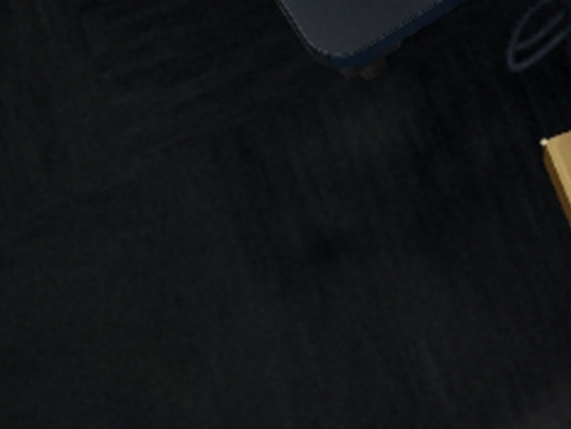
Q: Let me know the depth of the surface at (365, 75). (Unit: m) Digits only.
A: 1.52
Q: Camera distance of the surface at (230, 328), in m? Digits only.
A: 1.52
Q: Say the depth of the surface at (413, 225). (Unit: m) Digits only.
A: 1.51
